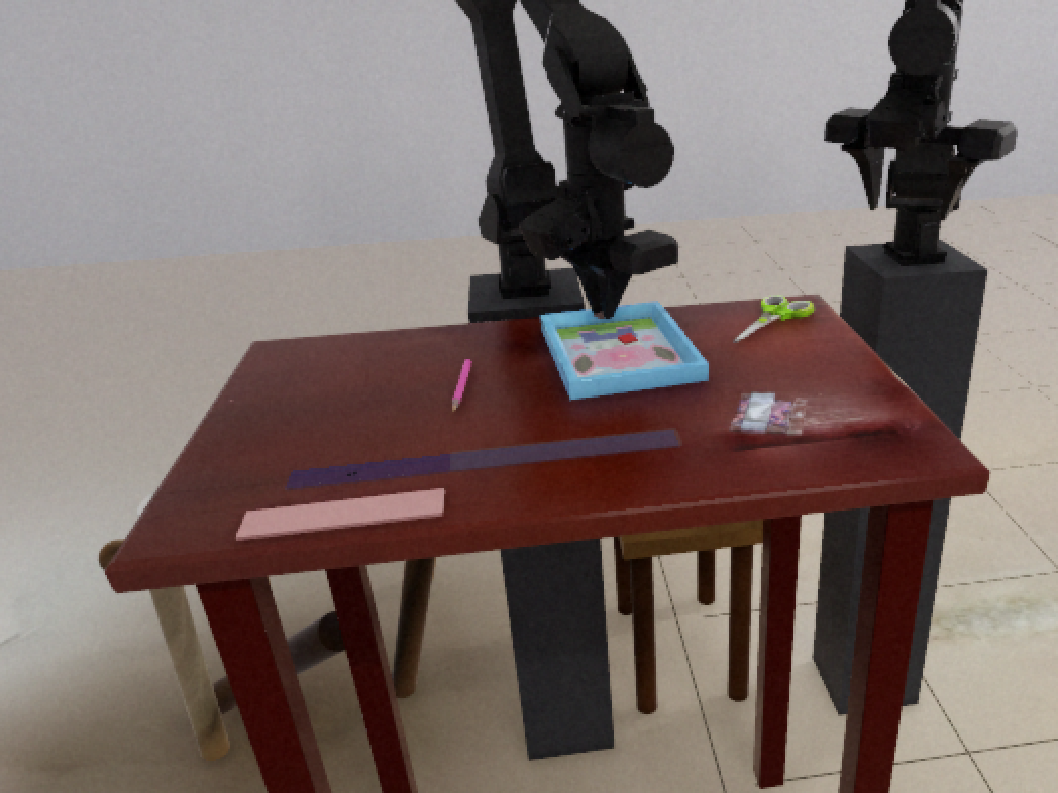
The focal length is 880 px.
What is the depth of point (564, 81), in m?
0.812
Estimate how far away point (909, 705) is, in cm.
150.3
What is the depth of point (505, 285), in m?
1.094
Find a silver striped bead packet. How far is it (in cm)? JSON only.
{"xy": [764, 420], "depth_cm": 78.0}
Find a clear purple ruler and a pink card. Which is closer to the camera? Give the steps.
Clear purple ruler: at (372, 469), depth: about 73.1 cm
Pink card: at (295, 523), depth: about 66.2 cm
Comparison: 66.2 < 73.1
Closer to the camera: pink card
